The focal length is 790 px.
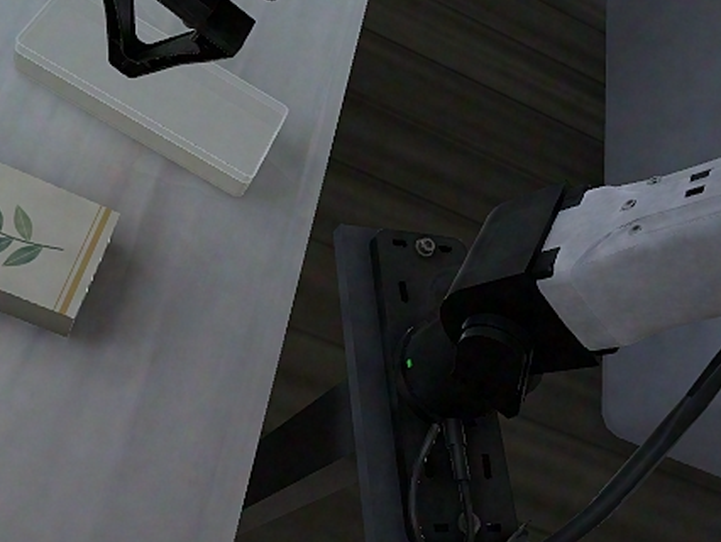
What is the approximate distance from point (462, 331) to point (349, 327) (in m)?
0.123

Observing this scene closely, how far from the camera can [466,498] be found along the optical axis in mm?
449

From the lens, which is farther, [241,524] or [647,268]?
[241,524]

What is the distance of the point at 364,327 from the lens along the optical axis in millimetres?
495

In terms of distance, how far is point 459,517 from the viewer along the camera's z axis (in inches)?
17.93

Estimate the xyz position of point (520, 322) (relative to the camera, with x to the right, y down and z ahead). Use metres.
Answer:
(0.074, 0.024, 0.380)

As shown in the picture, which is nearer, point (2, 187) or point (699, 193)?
point (699, 193)

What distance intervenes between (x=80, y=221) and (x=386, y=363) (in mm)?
201

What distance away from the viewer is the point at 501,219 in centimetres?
40.9

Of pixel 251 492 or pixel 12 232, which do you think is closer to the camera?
pixel 12 232

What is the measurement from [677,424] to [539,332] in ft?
0.226

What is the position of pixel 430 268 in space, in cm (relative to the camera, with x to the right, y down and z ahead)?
(4.5, -0.1, 52.7)

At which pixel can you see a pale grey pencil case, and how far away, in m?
(173, 116), 0.480 m

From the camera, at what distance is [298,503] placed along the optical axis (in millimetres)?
697

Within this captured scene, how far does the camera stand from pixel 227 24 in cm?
29.1

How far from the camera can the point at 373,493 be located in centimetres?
45.0

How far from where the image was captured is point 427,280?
521 mm

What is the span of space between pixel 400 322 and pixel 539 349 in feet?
0.408
